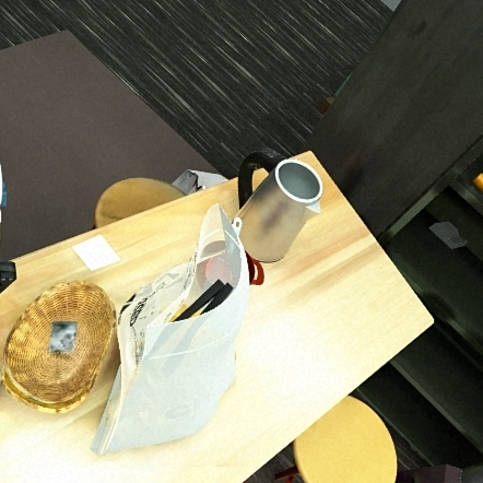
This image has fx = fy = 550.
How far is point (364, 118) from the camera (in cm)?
164.0
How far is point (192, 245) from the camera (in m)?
1.264
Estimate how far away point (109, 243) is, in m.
1.182
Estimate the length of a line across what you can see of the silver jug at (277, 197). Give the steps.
Real size ≈ 25.5 cm
Edges: (267, 263), (284, 157)
Size in the image = √((284 - 267)² + (263 - 157)²) = 107 px
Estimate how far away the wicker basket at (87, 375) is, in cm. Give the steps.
Real size ≈ 22.6 cm
Edges: (30, 397), (88, 282)
Size in the image = √((88 - 30)² + (397 - 282)²) = 129 px
Distance = focal length · real size / size in the image = 550 · 22.6 / 129 = 96.4 cm
